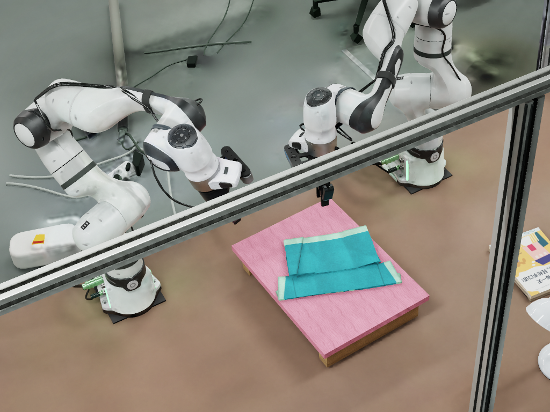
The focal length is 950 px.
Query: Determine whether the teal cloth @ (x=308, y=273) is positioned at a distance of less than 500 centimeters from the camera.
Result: yes
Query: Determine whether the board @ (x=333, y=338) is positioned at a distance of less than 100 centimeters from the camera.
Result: no
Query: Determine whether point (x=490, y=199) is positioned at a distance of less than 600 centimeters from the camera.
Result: yes
